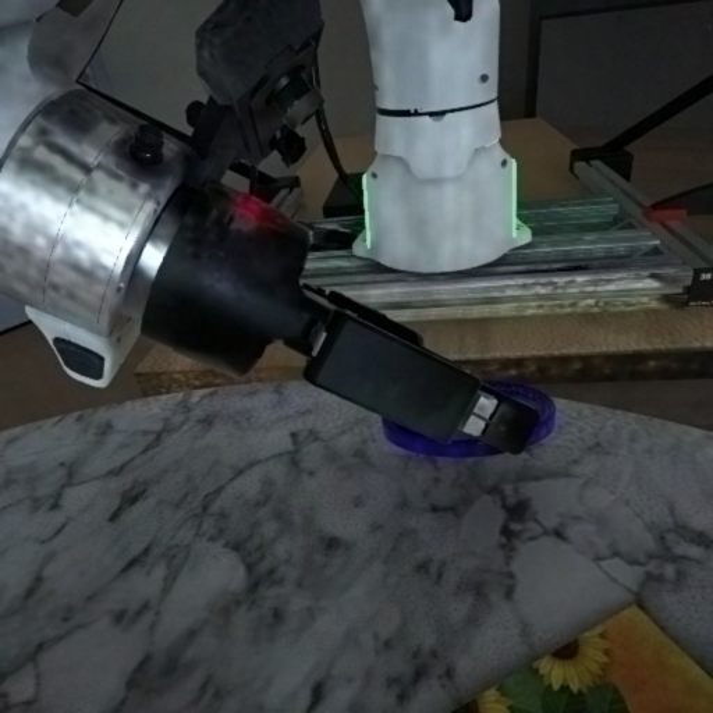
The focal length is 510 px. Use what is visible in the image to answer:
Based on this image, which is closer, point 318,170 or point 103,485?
point 103,485

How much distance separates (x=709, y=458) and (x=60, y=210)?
1.086 feet

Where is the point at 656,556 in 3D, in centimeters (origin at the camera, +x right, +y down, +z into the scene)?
(13.9, 9.3, 23.8)

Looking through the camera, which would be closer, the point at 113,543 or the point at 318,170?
the point at 113,543

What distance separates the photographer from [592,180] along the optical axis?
711 millimetres

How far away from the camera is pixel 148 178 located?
178 mm

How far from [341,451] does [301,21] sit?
23.1 centimetres

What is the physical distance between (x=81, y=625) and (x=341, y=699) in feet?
0.428

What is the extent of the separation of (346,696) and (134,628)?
0.105 metres

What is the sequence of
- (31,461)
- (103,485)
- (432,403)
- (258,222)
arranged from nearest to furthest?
(432,403)
(258,222)
(103,485)
(31,461)

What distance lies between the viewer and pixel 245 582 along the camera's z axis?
0.251 meters

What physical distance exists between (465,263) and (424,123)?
0.131 meters

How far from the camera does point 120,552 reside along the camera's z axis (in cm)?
27.5

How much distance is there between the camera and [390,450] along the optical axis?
1.041ft

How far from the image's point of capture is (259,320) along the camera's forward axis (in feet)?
0.642

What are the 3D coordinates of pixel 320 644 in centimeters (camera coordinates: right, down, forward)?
(-1.5, 12.4, 22.1)

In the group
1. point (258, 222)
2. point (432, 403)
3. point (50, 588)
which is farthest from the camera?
point (50, 588)

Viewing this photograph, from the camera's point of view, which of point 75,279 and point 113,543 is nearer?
point 75,279

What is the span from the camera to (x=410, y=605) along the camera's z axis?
0.231 meters

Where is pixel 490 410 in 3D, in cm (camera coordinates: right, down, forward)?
(5.2, 2.1, 19.7)

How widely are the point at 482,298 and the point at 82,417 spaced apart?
1.183ft

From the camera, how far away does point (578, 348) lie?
1.422 feet

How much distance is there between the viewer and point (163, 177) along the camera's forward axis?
0.181 metres
